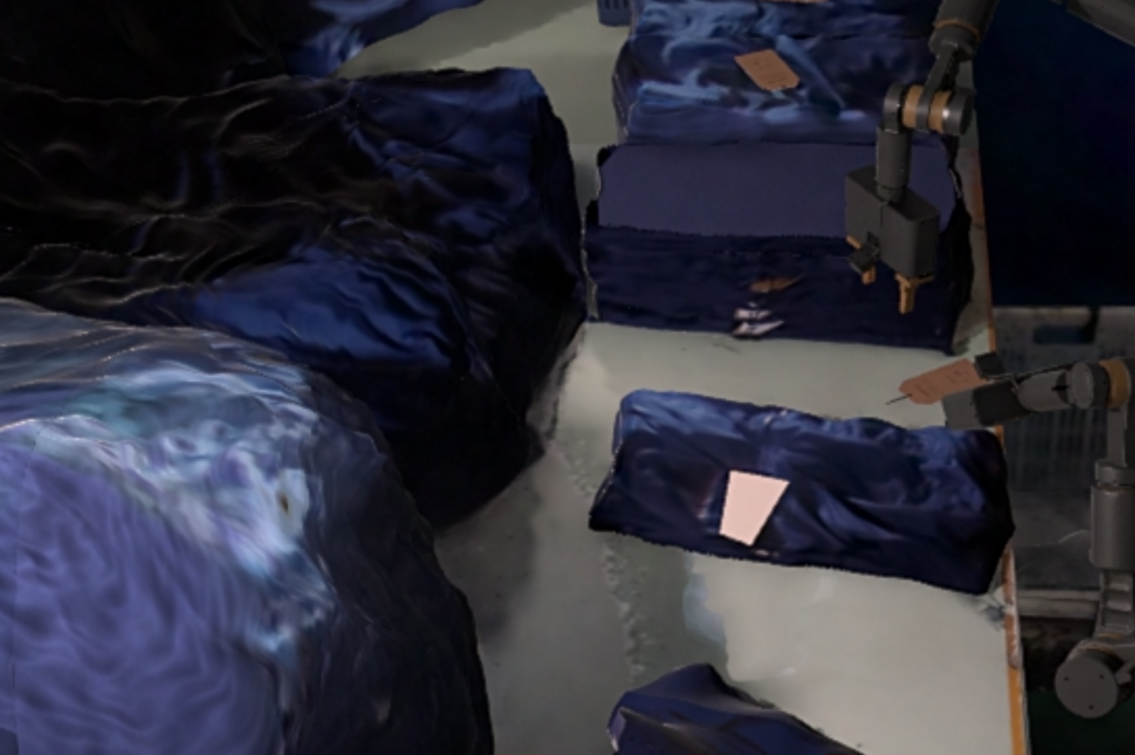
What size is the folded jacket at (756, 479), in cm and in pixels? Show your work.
Physical span ≈ 49.1 cm
Edge pixels: (611, 458), (1013, 517)
Span in pixels = √((1013 - 611)² + (517 - 458)²) = 406 px
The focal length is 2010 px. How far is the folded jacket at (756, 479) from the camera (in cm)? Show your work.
Depth = focal length × physical span / span in pixels = 2010 × 49.1 / 406 = 243.1 cm
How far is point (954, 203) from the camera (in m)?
2.798
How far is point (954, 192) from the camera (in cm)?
286.5
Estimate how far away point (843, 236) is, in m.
2.762
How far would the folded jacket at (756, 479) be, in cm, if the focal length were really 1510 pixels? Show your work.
Depth = focal length × physical span / span in pixels = 1510 × 49.1 / 406 = 182.6 cm
